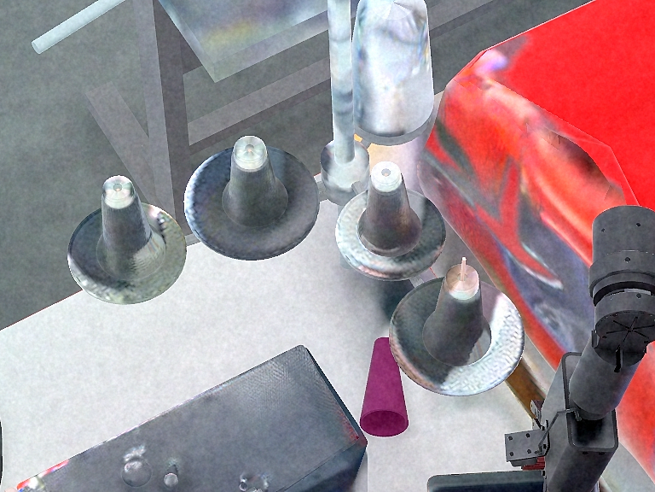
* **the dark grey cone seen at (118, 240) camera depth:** 2.15 metres
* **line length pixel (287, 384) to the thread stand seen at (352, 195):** 0.27 metres
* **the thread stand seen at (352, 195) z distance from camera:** 2.24 metres
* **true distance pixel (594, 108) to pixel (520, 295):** 0.25 metres
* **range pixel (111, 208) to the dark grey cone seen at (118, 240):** 0.05 metres
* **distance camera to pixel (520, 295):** 2.28 metres
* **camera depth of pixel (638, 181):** 2.07 metres
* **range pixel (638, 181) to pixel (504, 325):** 0.19 metres
